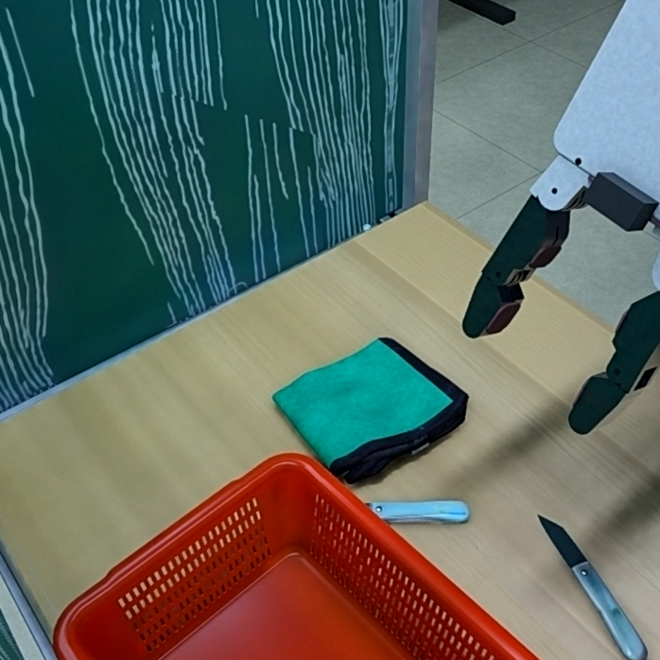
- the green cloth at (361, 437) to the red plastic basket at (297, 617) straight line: 7.5 inches
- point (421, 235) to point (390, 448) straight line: 15.7 inches
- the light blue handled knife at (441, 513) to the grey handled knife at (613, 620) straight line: 7.2 inches
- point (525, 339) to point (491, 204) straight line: 58.6 inches
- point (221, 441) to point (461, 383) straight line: 11.1 inches
